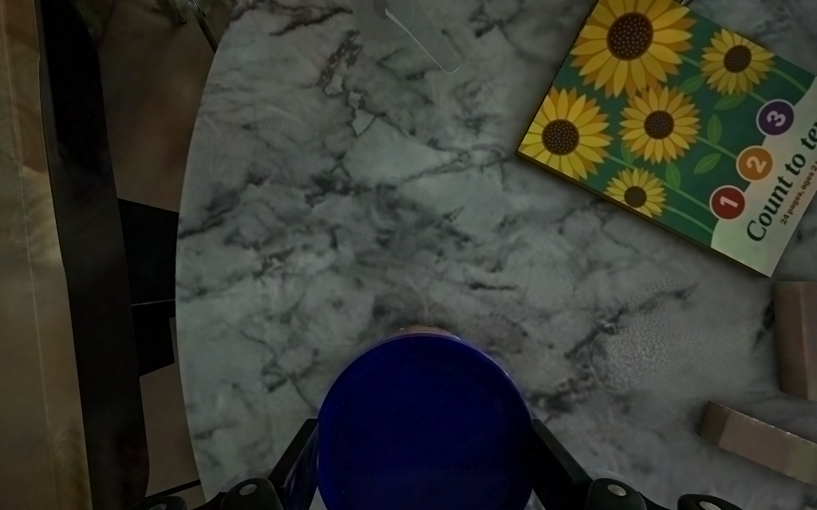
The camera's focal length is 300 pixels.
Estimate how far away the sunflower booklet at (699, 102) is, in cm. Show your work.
Actual size ≈ 13.3 cm
Edges: (641, 219), (735, 33)
Size in the image = √((735 − 641)² + (219 − 33)²) = 208 px
Depth = focal length × actual size ÷ size in the image = 300 × 13.3 ÷ 208 = 19.2 cm
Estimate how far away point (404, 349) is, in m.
0.118
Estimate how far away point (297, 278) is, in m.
0.217
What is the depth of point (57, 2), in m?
0.310
